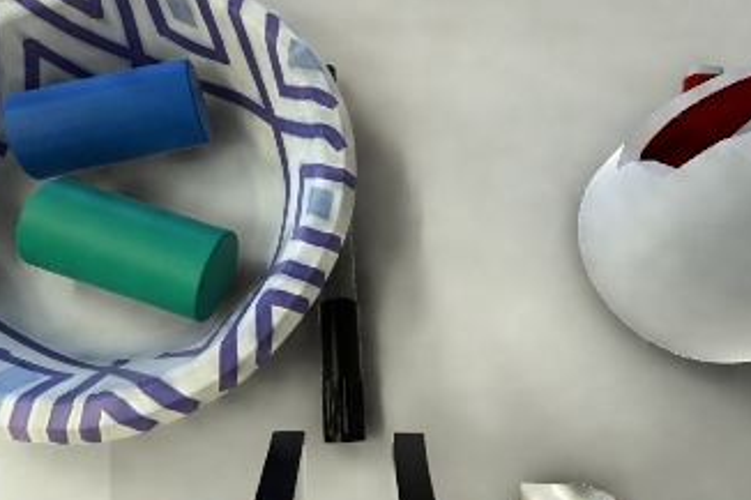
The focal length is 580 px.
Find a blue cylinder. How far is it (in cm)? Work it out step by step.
Pixel: (51, 114)
Edge pixels: (9, 141), (204, 100)
Size in the image = √((204 - 9)² + (141 - 100)²) = 199 px
True size ≈ 6.1 cm
Distance = focal length · true size / size in the image = 580 · 6.1 / 199 = 17.8 cm
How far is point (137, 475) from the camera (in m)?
0.18
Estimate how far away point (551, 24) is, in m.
0.23
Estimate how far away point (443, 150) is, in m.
0.21
